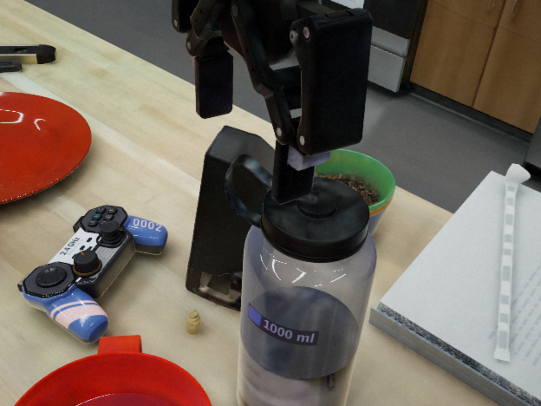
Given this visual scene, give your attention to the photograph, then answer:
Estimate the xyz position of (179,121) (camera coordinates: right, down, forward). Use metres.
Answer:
(-0.126, -0.113, 0.874)

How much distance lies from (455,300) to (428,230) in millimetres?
158

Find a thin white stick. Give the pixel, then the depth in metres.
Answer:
[514,180], 0.649 metres

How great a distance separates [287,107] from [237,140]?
0.859ft

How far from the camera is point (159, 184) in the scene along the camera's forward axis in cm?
75.5

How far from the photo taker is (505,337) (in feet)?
1.752

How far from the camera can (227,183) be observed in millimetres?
408

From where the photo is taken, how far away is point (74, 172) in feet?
2.506

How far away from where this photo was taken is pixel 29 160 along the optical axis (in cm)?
77.1

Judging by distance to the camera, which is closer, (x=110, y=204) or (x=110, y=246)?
(x=110, y=246)

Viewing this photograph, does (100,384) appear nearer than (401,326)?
Yes

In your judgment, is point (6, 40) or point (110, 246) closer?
point (110, 246)

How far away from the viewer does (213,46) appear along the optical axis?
1.164ft

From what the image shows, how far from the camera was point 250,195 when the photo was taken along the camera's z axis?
1.749ft

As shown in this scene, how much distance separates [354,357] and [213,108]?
0.211m

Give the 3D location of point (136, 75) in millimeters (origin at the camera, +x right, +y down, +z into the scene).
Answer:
(-206, -197, 975)

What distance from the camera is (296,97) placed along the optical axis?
29.7cm

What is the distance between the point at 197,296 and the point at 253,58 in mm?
374
